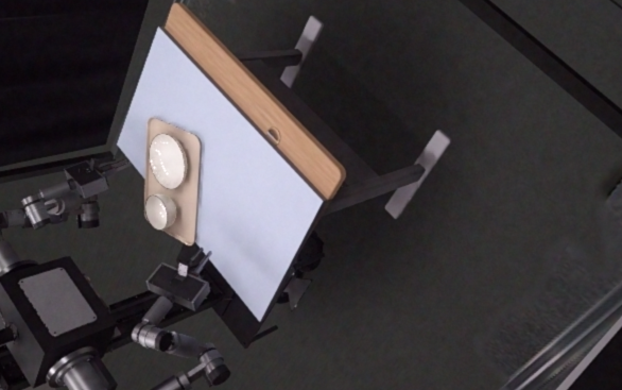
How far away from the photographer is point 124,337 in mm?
2282

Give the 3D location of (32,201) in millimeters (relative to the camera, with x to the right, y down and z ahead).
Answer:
(-840, 19, 2019)

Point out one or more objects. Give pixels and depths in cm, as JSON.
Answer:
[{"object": "white plate", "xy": [168, 156], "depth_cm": 214.4}, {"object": "white bowl", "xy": [157, 205], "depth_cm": 221.2}]

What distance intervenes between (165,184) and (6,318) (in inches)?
23.83

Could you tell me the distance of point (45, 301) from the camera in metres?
1.943

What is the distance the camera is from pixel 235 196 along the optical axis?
1986 mm

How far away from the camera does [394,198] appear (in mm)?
2402

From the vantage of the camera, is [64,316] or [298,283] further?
[298,283]

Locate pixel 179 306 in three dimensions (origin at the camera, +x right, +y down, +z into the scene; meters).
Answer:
(-0.493, 0.419, 2.515)

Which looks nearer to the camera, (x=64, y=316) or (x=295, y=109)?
(x=64, y=316)

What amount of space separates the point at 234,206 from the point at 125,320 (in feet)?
2.197

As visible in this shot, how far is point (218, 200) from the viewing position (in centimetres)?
204.2

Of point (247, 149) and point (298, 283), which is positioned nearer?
point (247, 149)

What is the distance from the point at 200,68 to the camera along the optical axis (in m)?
1.982

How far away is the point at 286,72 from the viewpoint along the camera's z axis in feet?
8.590

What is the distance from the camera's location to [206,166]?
2045mm

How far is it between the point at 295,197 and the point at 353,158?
40.1cm

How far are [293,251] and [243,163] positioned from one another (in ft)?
0.970
